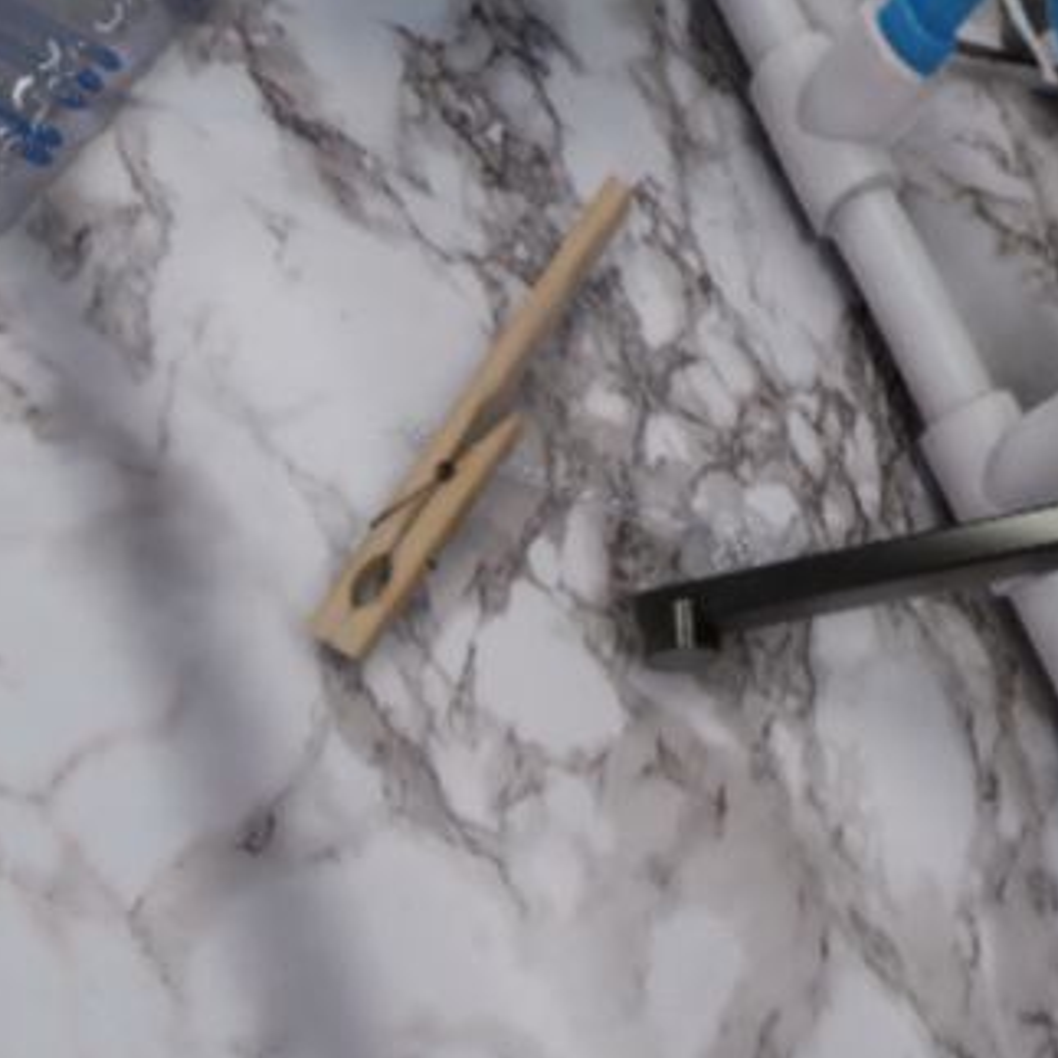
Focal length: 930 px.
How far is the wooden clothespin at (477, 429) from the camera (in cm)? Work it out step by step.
Physical size ≈ 17.6 cm
Edge pixels: (337, 647), (631, 194)
Size in the image = √((631 - 337)² + (647 - 194)²) = 540 px
Distance = focal length · physical size / size in the image = 930 · 17.6 / 540 = 30.3 cm
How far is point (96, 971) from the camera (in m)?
0.25
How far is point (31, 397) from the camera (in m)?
0.29
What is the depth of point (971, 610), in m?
0.33
